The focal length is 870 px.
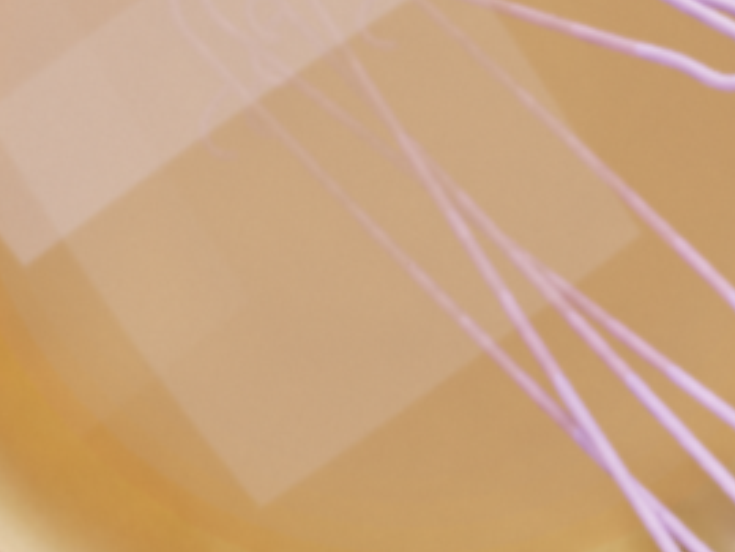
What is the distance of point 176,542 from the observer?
0.253m

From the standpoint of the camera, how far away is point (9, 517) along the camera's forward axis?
21.5cm

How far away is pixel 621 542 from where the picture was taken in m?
0.290

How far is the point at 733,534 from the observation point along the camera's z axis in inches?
10.82
